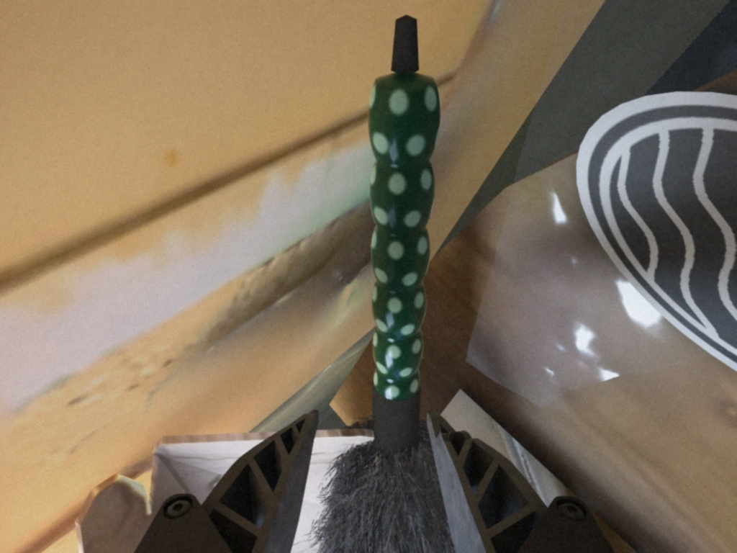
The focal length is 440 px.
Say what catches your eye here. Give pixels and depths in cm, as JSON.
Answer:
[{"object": "feather duster", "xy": [401, 465], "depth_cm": 18.7}]

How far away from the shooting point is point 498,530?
0.10m

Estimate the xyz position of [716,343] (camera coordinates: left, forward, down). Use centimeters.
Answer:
(-9.7, 12.1, 1.8)

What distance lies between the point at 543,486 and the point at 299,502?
5.78 inches

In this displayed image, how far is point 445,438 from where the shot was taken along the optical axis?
13.5 centimetres

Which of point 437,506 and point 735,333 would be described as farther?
point 437,506

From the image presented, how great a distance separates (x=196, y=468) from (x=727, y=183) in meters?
0.23

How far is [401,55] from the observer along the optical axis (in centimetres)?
10.5

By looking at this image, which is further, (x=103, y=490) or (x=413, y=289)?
(x=103, y=490)

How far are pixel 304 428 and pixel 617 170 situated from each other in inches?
4.64

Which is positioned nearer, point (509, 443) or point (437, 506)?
point (437, 506)

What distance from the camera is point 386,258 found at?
0.434ft

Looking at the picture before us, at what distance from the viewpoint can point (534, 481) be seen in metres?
0.22

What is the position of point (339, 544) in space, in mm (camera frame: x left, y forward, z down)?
(14, 213, 131)

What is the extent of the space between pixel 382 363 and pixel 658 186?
3.95 inches

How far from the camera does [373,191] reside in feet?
0.41

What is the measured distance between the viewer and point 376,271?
138 millimetres

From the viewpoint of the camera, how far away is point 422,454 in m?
0.19
